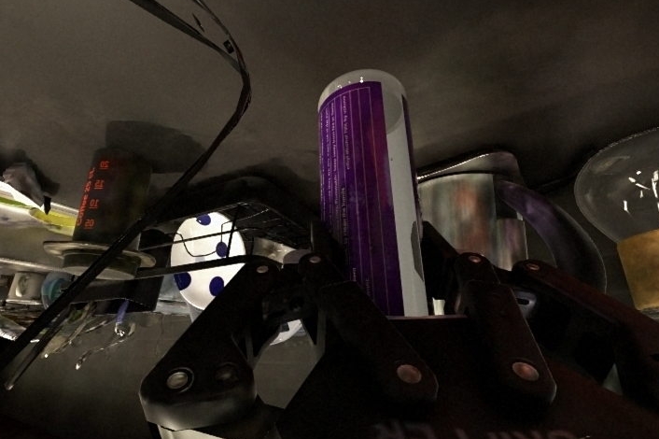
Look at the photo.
| fingertips → the dark cylindrical container at pixel [105, 219] | 30.3cm |
